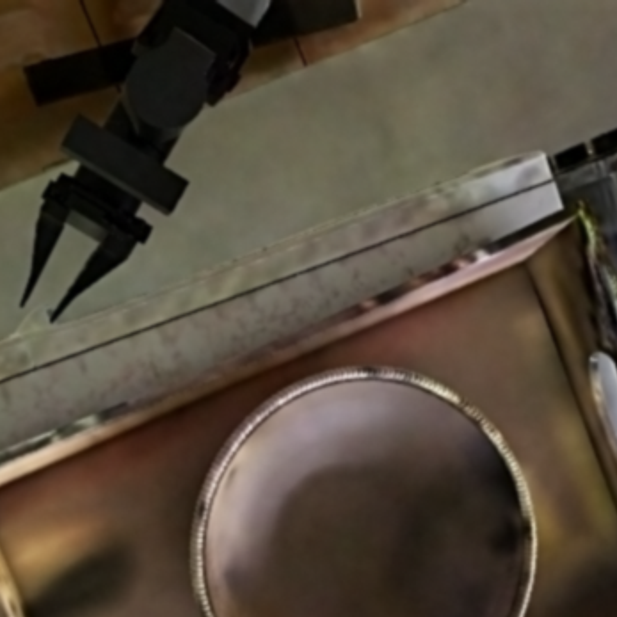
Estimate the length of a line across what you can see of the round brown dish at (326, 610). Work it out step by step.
Real span ≈ 24.8 cm
Edges: (190, 549), (535, 549)
Apparent span = 535 - 190 = 345 px
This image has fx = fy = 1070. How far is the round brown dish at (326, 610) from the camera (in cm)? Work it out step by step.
Depth = focal length · real span / apparent span = 1070 · 24.8 / 345 = 76.9 cm
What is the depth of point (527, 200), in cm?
81.8
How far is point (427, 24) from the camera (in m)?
1.118
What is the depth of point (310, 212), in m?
1.100
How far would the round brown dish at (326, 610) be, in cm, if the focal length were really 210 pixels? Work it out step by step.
Depth = focal length · real span / apparent span = 210 · 24.8 / 345 = 15.1 cm
